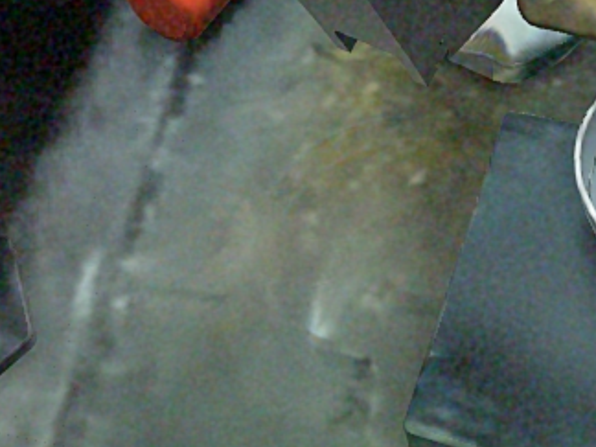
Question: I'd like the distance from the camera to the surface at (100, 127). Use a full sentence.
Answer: The camera sees the surface at (100, 127) at a depth of 36.4 centimeters.

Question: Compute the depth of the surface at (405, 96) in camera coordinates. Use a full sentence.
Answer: From the viewpoint of this photo, the surface at (405, 96) is 34.2 centimeters away.

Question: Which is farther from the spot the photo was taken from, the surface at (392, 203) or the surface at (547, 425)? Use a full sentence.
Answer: Given the surface at (392, 203) and the surface at (547, 425), the farther one from the lens is the surface at (392, 203).

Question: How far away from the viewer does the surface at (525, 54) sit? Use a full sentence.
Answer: The surface at (525, 54) lies at roughly 32.8 centimeters from the camera.

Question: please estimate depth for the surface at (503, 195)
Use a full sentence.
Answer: The distance from the camera to the surface at (503, 195) is 28.8 centimeters.

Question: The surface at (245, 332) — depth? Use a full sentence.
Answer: The camera sees the surface at (245, 332) at a depth of 30.0 centimeters.

